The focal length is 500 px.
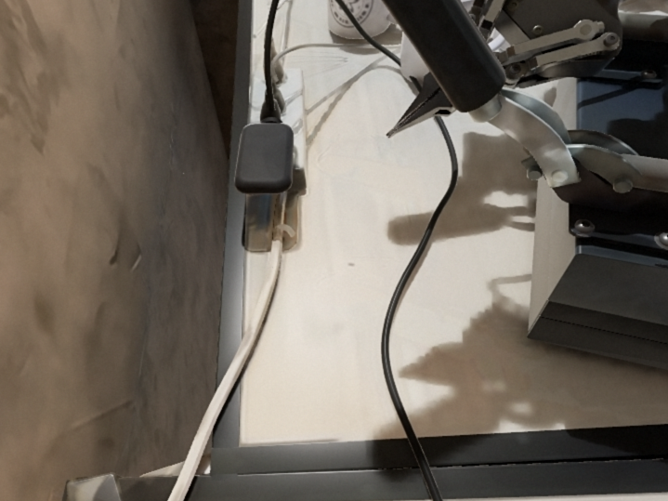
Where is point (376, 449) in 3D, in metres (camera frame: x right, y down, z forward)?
(0.028, 0.136, 0.341)

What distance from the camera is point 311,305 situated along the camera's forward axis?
412 mm

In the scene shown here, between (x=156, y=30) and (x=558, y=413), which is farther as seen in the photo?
(x=156, y=30)

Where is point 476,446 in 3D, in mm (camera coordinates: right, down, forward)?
(94, 132, 343)

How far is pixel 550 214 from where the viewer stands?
15.68 inches

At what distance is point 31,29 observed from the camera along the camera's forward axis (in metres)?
0.38

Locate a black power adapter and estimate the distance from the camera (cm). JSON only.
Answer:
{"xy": [263, 166], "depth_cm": 43.2}

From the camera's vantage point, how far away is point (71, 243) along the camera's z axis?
1.345 feet

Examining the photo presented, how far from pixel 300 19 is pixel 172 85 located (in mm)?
259

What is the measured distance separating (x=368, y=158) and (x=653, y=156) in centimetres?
24.5

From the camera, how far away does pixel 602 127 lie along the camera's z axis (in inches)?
14.42

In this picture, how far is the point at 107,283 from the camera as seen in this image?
47.6 cm

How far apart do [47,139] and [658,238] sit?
17.00 inches

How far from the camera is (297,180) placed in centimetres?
48.4

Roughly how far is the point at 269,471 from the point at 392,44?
53.1 centimetres

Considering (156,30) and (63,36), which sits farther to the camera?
(156,30)

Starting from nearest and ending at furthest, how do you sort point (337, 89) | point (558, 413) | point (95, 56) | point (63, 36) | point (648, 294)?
point (648, 294) → point (558, 413) → point (63, 36) → point (95, 56) → point (337, 89)

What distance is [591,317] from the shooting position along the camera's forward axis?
34.4cm

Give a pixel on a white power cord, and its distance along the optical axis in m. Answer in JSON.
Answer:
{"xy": [250, 335], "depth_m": 0.384}
